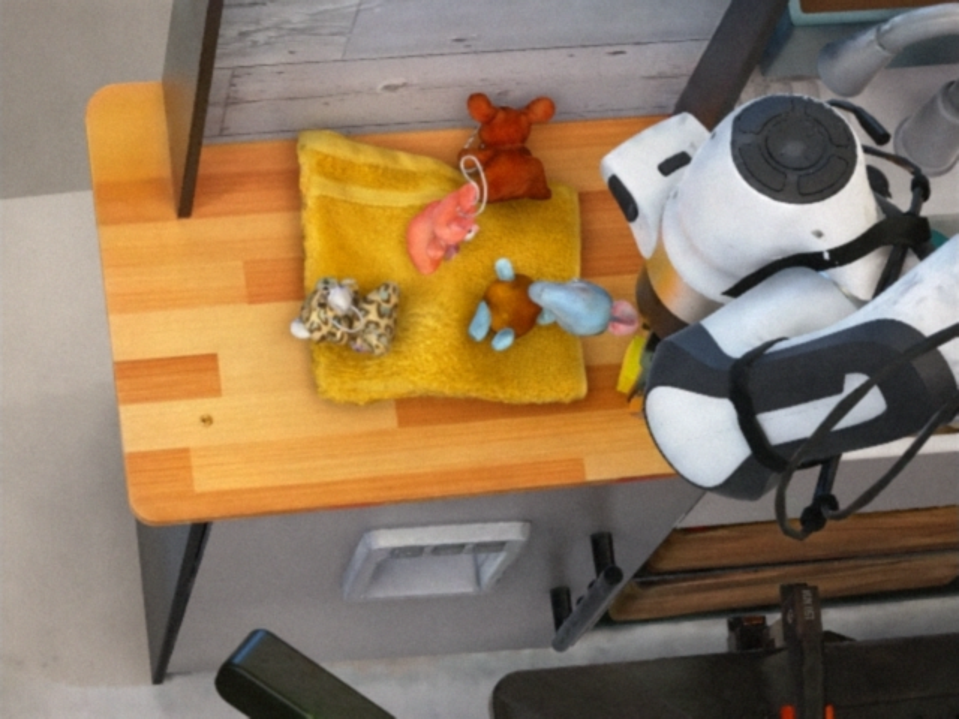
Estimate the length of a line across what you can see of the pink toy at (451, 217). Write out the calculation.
True size: about 3.7 cm
Edge pixels: (431, 201), (473, 236)
Size in the image = sqrt((473 - 431)^2 + (236 - 201)^2) = 55 px
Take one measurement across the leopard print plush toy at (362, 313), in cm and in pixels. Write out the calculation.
True size: about 6.1 cm
Edge pixels: (304, 301), (397, 321)
Size in the image = sqrt((397 - 304)^2 + (321 - 301)^2) = 95 px
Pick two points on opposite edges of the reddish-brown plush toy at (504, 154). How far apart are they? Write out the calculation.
True size: about 6.3 cm
Edge pixels: (502, 201), (507, 106)
Size in the image = sqrt((507 - 502)^2 + (201 - 106)^2) = 95 px
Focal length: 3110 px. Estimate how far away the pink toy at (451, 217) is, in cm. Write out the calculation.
Distance from the camera = focal length * true size / size in the image = 3110 * 3.7 / 55 = 209.2 cm
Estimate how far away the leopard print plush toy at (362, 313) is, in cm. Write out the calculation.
Distance from the camera = focal length * true size / size in the image = 3110 * 6.1 / 95 = 199.7 cm
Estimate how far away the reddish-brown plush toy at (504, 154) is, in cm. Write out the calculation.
Distance from the camera = focal length * true size / size in the image = 3110 * 6.3 / 95 = 206.2 cm
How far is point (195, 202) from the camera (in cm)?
201.9
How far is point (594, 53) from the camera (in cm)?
197.6
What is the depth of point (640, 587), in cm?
240.5
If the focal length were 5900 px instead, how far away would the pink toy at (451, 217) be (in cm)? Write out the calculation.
Distance from the camera = focal length * true size / size in the image = 5900 * 3.7 / 55 = 396.9 cm
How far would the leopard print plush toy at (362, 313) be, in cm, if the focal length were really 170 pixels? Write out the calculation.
Distance from the camera = focal length * true size / size in the image = 170 * 6.1 / 95 = 10.9 cm
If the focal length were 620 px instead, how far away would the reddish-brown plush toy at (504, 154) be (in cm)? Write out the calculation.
Distance from the camera = focal length * true size / size in the image = 620 * 6.3 / 95 = 41.1 cm
